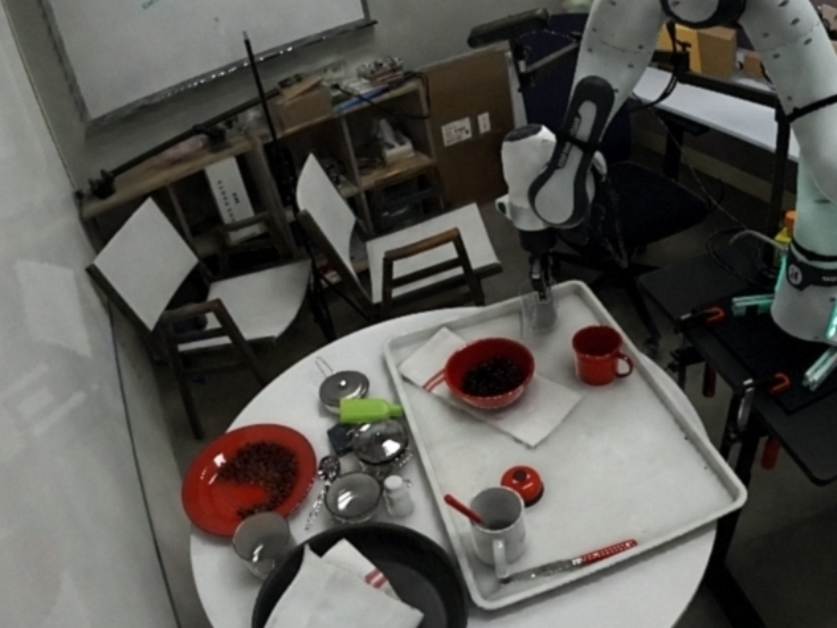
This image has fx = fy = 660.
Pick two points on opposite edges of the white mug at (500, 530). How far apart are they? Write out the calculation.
Actual size ≈ 8.1 cm
Endpoints: (471, 534), (527, 528)
Size in the image = √((527 − 471)² + (534 − 528)²) = 56 px
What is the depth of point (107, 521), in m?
0.99
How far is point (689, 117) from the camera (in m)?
2.08
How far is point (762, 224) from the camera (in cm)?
276.0
